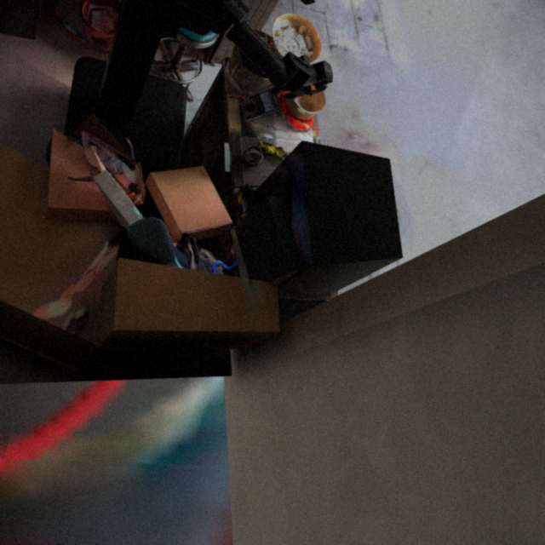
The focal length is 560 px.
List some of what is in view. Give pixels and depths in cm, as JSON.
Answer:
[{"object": "brown cardboard box", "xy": [192, 192], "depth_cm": 240.7}, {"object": "large black box", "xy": [339, 255], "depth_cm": 204.9}]

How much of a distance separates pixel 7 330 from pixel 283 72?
5.477 feet

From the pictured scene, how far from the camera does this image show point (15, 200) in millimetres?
2218

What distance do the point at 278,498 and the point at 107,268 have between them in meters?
1.30

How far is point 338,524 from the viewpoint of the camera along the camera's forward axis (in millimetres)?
2099

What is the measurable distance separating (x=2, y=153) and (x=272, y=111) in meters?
1.19

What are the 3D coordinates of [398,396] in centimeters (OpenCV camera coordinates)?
(40.8, 40.3, 181.3)

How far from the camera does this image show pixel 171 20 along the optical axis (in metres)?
2.25

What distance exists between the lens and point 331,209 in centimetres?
209.6

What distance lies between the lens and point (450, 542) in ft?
5.16

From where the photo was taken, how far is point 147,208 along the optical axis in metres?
2.56

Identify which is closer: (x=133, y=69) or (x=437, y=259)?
(x=437, y=259)

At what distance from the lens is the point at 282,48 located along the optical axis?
8.859 ft

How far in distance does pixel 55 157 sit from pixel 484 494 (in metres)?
1.93

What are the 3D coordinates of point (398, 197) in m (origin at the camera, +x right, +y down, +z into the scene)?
(0.969, -0.575, 4.301)

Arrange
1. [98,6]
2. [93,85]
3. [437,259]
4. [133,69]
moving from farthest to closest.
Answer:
[98,6]
[93,85]
[133,69]
[437,259]

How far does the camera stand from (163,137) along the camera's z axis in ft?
10.05

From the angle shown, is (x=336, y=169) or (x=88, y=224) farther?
(x=88, y=224)
